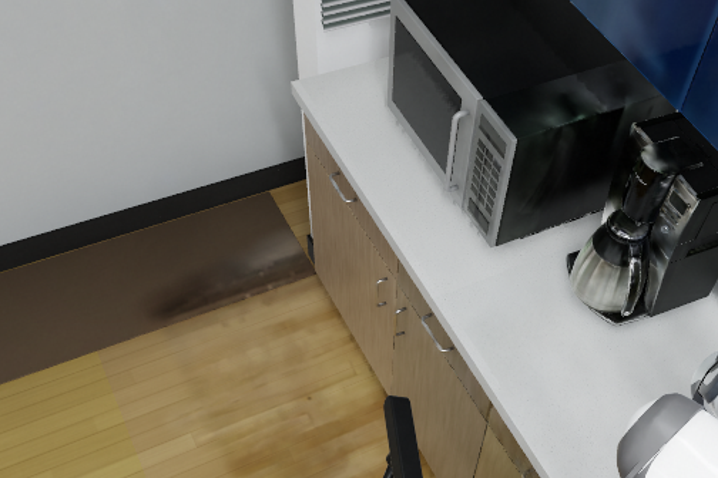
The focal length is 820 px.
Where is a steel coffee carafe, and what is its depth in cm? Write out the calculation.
Pixel: (606, 263)
Opposite edges: (578, 255), (646, 278)
Size in pixels = sqrt((646 - 578)**2 + (278 - 255)**2) = 72 px
True size ~ 14.4 cm
Distance from the camera = focal length * true size / size in pixels = 820 * 14.4 / 72 = 164.0 cm
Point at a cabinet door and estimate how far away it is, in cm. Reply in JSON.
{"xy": [415, 357], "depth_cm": 204.9}
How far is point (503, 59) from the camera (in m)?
1.642
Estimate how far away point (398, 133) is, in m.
1.969
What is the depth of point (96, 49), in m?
2.244
